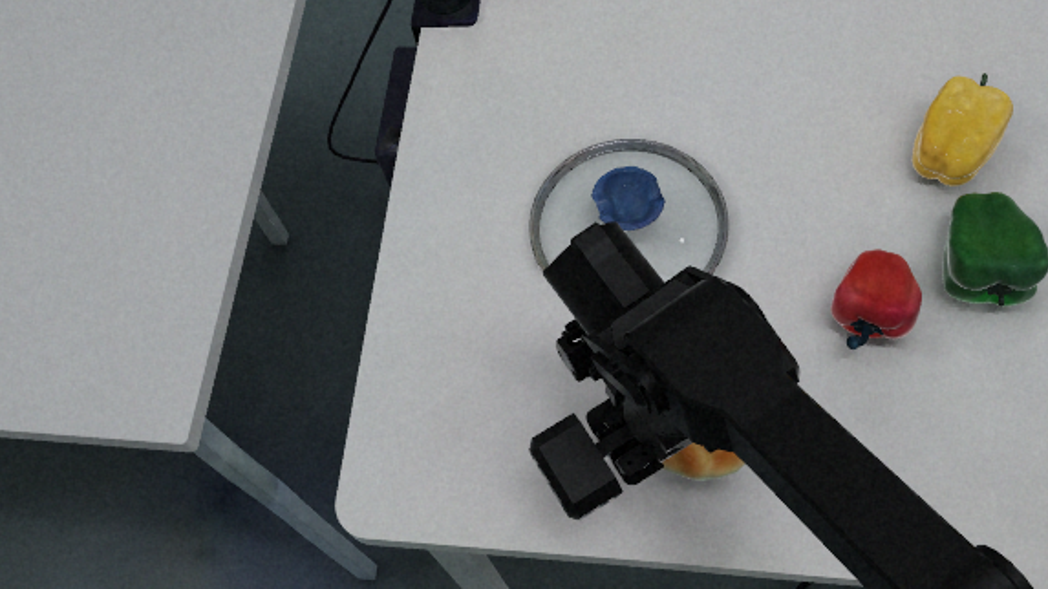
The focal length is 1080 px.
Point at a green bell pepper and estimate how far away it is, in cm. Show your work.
Pixel: (1001, 267)
Edge pixels: (995, 192), (995, 303)
Size in the image = 303 - 192 = 111 px
True size ≈ 8.8 cm
Depth = focal length * true size / size in the image = 1080 * 8.8 / 111 = 85.6 cm
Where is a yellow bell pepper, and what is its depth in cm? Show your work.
Pixel: (977, 134)
Edge pixels: (933, 179), (986, 86)
Size in the image = sqrt((986 - 933)^2 + (179 - 86)^2) = 107 px
True size ≈ 8.6 cm
Depth = focal length * true size / size in the image = 1080 * 8.6 / 107 = 86.8 cm
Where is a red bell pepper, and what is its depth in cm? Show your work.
Pixel: (886, 295)
Edge pixels: (834, 317), (914, 279)
Size in the image = sqrt((914 - 834)^2 + (317 - 279)^2) = 89 px
True size ≈ 6.6 cm
Depth = focal length * true size / size in the image = 1080 * 6.6 / 89 = 80.1 cm
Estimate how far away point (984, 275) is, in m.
0.82
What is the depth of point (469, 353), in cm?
91.7
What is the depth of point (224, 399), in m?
1.75
